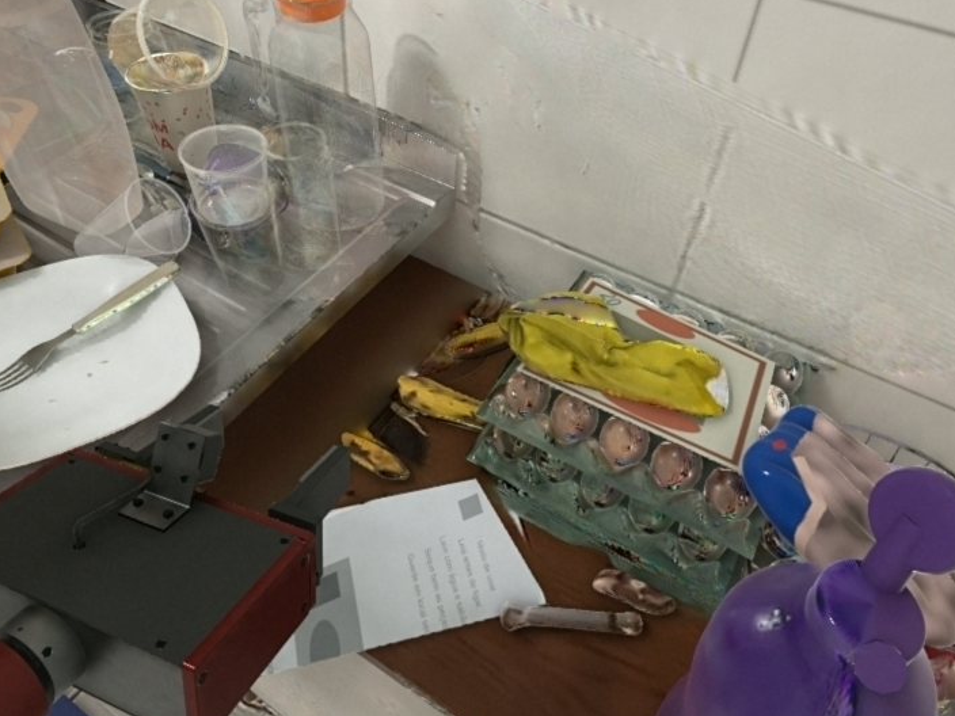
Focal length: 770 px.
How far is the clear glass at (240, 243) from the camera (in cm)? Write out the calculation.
Actual size ~ 6.1 cm
Edge pixels: (210, 248), (279, 239)
Size in the image = sqrt((279 - 210)**2 + (248 - 239)**2) = 70 px
Depth = focal length * actual size / size in the image = 770 * 6.1 / 70 = 67.1 cm
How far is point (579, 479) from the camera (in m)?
0.707
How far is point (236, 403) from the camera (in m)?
0.659
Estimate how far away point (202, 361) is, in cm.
67.8
